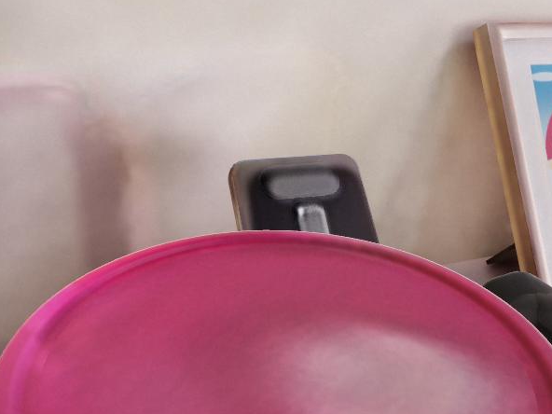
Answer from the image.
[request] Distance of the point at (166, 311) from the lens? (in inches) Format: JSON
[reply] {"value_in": 3.5}
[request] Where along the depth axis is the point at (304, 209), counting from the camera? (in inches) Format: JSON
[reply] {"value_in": 10.7}
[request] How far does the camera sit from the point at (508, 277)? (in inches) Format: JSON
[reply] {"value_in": 11.5}
